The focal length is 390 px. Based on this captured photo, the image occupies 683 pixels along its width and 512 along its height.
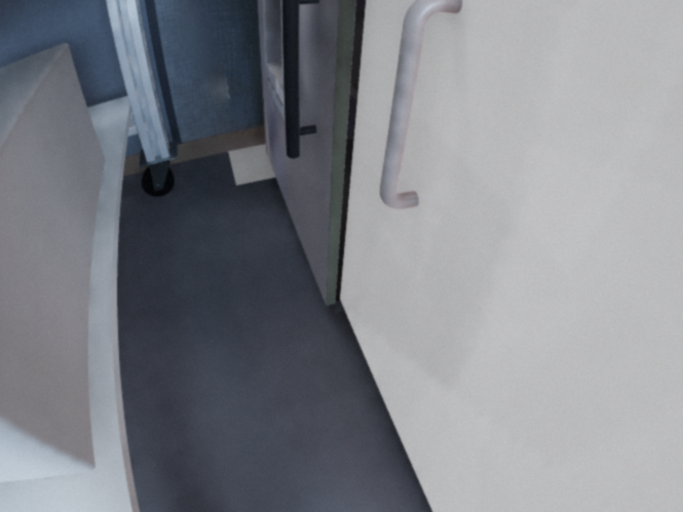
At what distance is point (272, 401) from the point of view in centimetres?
41.8

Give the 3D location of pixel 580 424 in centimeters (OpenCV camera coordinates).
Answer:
(9.8, 6.8, 12.9)

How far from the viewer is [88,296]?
0.269m

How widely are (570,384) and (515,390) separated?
0.042 m

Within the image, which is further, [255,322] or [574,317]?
[255,322]

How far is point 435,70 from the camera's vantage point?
0.175m

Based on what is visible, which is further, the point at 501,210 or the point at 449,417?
the point at 449,417

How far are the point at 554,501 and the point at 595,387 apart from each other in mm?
77

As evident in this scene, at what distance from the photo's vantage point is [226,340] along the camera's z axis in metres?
0.466

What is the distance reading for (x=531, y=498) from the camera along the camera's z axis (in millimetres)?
166

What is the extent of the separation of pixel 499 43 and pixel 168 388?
18.06 inches

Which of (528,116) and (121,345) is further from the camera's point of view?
(121,345)

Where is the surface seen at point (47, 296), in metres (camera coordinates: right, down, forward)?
(-0.184, 0.024, 0.198)

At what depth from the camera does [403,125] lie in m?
0.182

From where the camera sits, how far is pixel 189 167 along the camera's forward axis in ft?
2.256

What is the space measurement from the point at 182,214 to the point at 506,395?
56.4cm

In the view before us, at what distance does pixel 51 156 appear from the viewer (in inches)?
9.31
